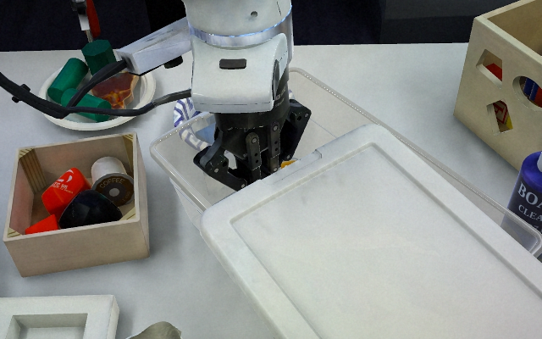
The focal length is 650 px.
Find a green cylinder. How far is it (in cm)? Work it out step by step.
Location: (56, 91)
Edge pixels: (54, 100), (82, 60)
Size in pixels = √((82 − 54)² + (100 − 60)²) = 49 px
Real size ≈ 6.6 cm
Depth = focal length × real size ÷ size in pixels = 650 × 6.6 ÷ 49 = 87.6 cm
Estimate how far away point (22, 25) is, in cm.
235.2
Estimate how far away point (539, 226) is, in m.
0.583
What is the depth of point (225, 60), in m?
0.513
